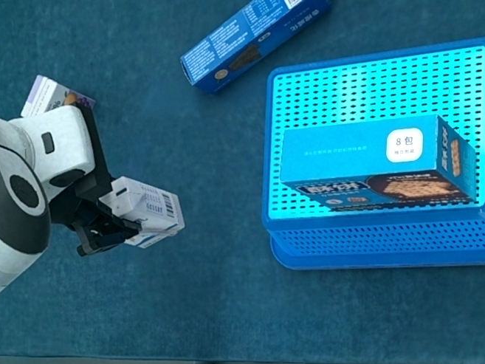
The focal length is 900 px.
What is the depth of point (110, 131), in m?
1.311
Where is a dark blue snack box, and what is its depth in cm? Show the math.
Position in the image: (266, 29)
Edge pixels: (238, 11), (268, 53)
Apparent size = √((268 − 238)² + (53 − 11)²) = 52 px
Physical size ≈ 6.7 cm
Depth = focal length × physical size ÷ apparent size = 900 × 6.7 ÷ 52 = 116.0 cm
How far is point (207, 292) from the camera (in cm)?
120.0
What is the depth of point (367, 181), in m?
0.877
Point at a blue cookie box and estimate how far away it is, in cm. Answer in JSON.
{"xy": [372, 156], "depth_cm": 85.0}
